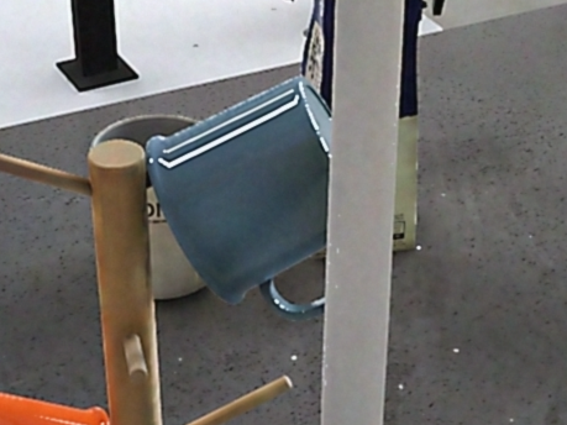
the blue mug near <263, 157> depth from viewpoint (centimetres): 55.6
measured depth of the point at <429, 92> (centimetres): 120.9
distance camera to the point at <362, 337> (centimetres): 47.0
farther from camera (the point at <227, 266> vs the point at <444, 183>): point at <444, 183>
